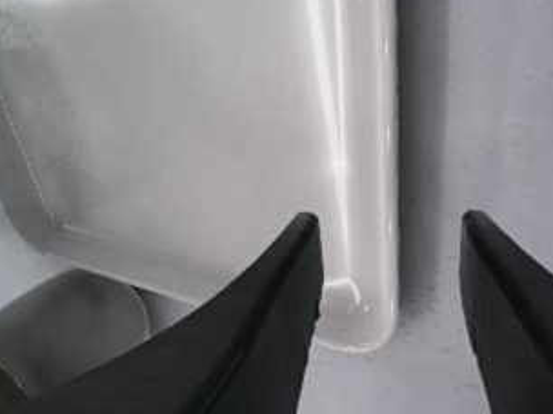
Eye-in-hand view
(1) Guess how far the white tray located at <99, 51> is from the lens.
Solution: Somewhere near 8.9 inches.
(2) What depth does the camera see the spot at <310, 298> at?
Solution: Around 4.0 inches.
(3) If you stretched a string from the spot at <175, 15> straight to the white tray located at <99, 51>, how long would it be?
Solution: 2.1 inches
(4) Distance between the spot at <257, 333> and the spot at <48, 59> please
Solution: approx 9.0 inches
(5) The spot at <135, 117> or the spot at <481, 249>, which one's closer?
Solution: That would be the spot at <481, 249>.
